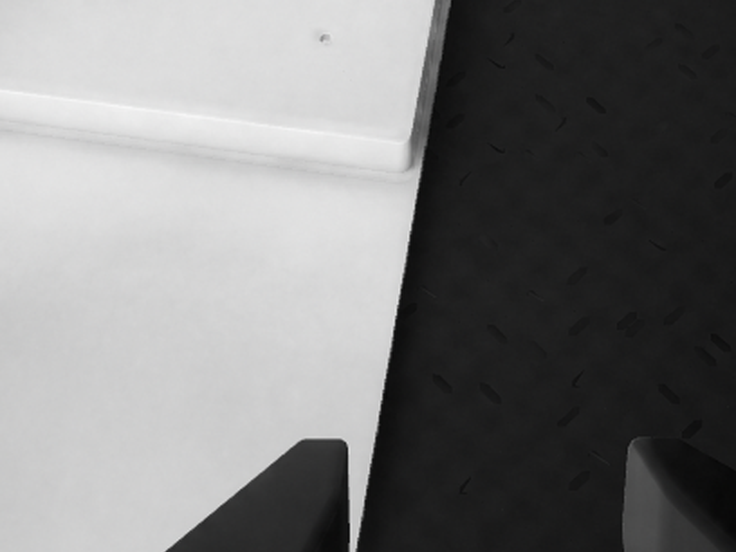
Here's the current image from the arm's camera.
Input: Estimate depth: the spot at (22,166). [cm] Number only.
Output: 28.4
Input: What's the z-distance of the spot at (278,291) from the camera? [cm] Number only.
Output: 26.9
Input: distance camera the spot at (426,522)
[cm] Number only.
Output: 25.3
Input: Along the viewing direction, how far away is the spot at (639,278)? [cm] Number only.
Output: 27.8
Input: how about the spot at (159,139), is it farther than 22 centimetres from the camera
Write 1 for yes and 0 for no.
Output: 1
